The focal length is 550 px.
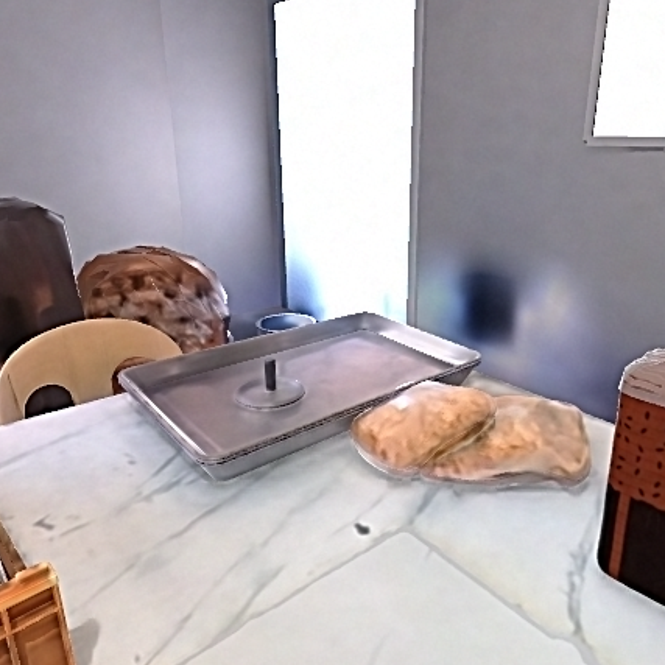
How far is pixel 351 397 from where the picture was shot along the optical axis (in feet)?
3.171

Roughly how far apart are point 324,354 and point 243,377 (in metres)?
0.189

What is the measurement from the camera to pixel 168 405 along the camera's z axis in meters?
0.963

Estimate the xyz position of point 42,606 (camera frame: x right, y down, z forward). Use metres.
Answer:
(-0.226, 0.222, 0.473)

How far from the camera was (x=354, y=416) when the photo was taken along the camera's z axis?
881mm

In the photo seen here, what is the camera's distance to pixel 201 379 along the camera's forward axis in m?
1.064

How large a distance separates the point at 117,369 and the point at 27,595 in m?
1.500

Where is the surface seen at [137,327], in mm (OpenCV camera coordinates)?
(-405, -4, 1240)

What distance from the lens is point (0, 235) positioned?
5.186 feet

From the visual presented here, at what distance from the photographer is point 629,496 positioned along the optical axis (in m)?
0.528

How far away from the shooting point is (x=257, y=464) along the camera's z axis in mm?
805

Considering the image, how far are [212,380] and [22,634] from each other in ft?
1.983

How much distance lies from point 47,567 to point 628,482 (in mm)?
529

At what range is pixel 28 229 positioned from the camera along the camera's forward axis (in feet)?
5.278
